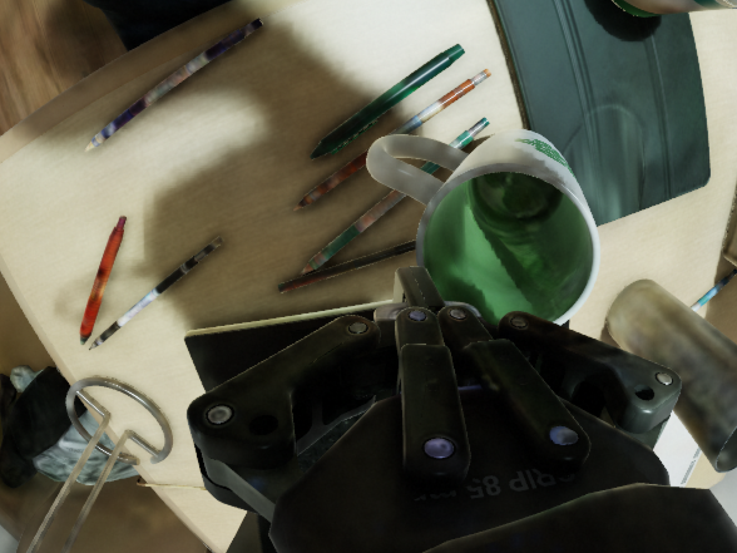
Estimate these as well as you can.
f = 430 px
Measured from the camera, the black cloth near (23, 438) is sixty-eight centimetres away.
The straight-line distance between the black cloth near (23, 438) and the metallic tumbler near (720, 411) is one hundred twelve centimetres.
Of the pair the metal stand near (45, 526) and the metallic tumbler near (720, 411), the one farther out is the metal stand.
